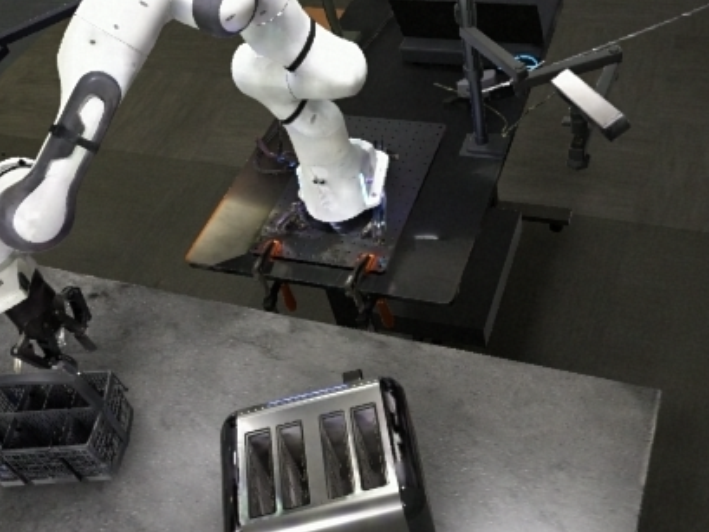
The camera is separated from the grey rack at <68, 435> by 1.48 m.
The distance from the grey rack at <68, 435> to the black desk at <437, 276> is 0.72 m.
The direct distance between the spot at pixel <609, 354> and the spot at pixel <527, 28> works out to 1.13 m.
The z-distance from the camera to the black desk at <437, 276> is 1.67 m.
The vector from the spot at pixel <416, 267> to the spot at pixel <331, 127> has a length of 0.32 m.
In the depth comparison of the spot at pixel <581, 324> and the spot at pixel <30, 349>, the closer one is the spot at pixel <30, 349>.
